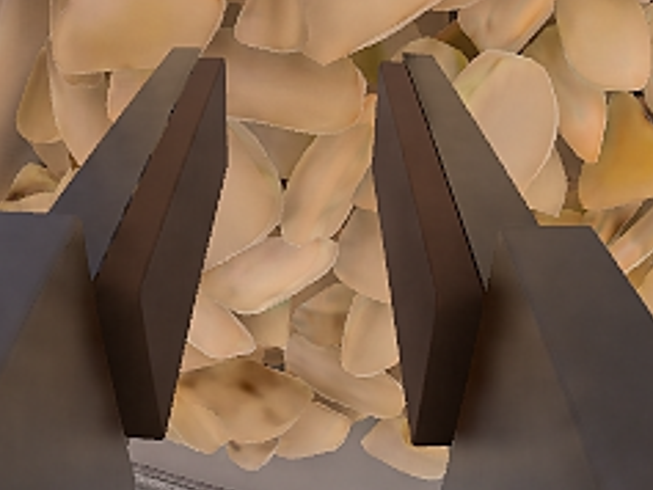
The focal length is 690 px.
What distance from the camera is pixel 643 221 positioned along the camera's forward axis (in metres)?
0.17

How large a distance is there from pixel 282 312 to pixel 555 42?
0.10 m

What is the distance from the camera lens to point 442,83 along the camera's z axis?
0.07 meters

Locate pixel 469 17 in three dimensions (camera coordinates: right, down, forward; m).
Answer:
(0.032, -0.051, 0.147)

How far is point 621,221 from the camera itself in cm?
17.0

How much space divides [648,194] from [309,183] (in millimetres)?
86

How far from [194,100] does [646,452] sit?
55 mm

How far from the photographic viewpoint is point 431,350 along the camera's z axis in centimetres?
4.5

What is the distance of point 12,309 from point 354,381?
7.19 inches

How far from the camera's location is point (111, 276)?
4.3 cm

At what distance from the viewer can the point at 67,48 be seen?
130 millimetres

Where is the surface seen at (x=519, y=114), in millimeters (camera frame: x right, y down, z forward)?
(41, -27, 141)

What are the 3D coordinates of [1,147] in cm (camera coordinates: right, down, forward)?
(-9.0, -2.5, 17.6)

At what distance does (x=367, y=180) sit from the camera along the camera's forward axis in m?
0.16

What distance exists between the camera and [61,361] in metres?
0.04

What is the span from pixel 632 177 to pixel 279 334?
0.11 metres

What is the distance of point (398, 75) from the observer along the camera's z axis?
76 mm
